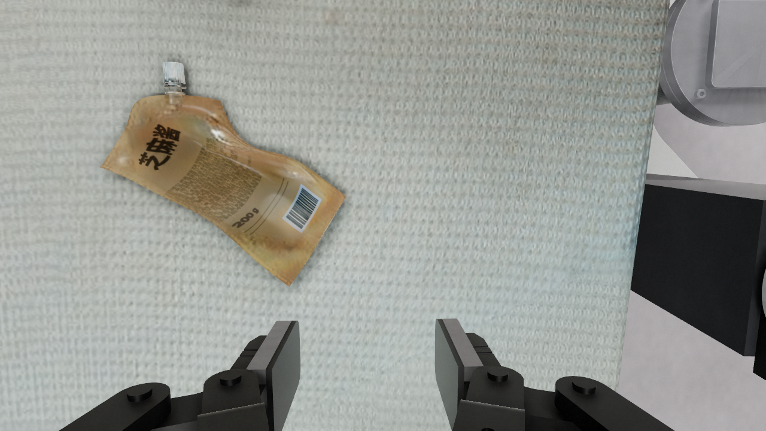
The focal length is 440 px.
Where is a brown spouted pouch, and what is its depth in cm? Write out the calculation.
Position in the image: (282, 236)
Edges: (129, 114), (322, 236)
Apparent size = sqrt((322 - 129)^2 + (236 - 114)^2) = 228 px
Physical size ≈ 18.6 cm
Depth = focal length * physical size / apparent size = 440 * 18.6 / 228 = 35.9 cm
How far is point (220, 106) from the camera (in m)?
0.363
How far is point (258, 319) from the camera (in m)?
0.396
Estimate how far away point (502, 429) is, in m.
0.077
